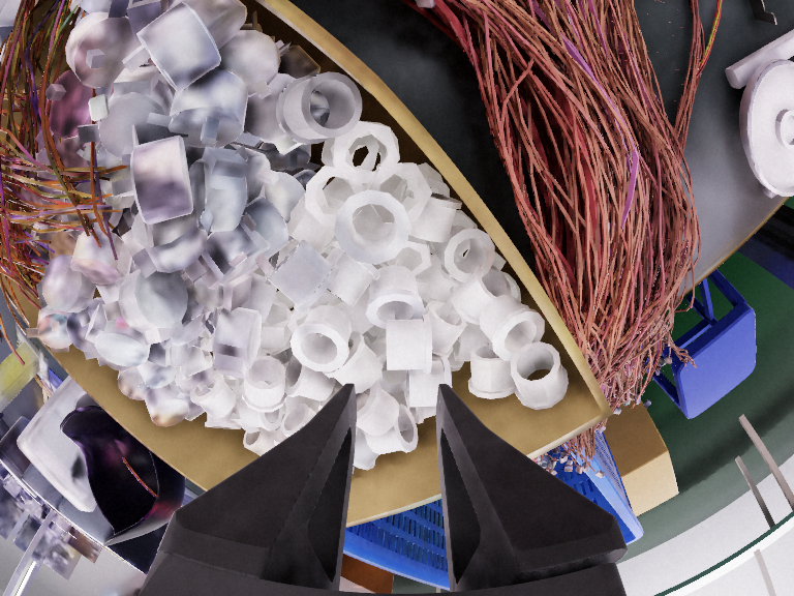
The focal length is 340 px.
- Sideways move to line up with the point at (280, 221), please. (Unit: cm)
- 4.5 cm left
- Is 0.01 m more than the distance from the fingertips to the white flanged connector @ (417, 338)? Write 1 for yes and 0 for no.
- 0
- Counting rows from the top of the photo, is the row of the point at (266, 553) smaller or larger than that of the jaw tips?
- larger
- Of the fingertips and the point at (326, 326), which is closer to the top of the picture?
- the point at (326, 326)
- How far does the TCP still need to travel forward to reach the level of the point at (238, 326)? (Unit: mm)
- 20 mm
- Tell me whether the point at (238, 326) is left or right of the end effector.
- left
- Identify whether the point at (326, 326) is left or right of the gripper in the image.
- left
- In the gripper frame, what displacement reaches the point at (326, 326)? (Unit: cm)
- 2.6 cm left, 1.5 cm up, 2.1 cm forward
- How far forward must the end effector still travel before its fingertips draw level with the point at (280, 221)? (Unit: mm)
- 39 mm
